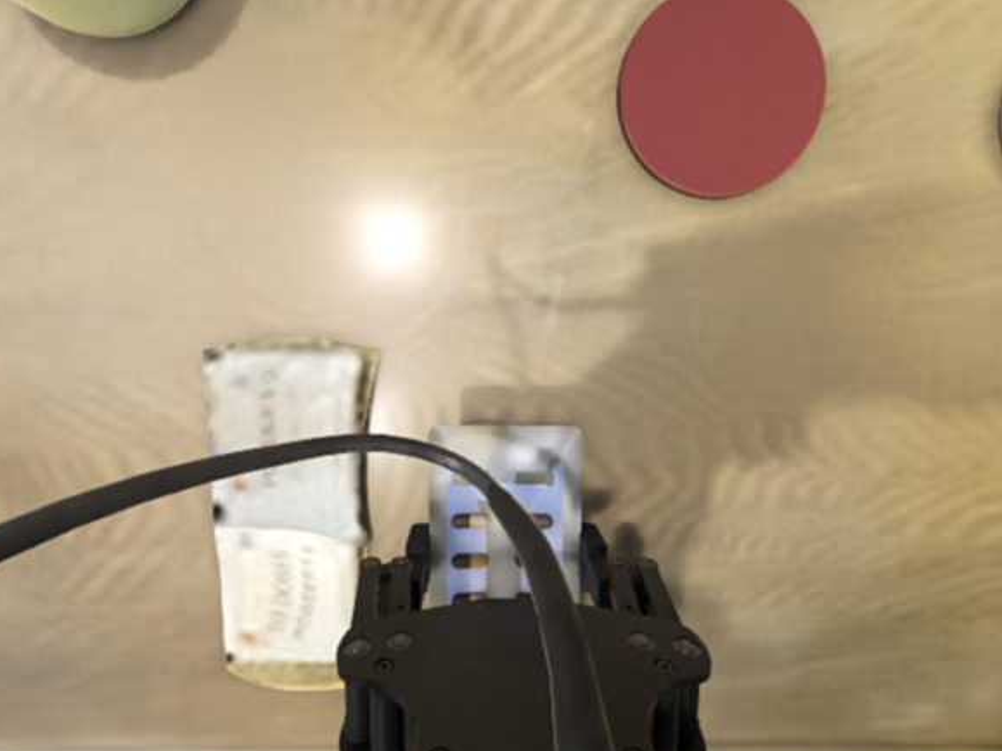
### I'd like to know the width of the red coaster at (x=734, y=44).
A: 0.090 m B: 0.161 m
A: 0.090 m

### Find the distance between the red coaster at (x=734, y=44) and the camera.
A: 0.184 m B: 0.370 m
A: 0.184 m

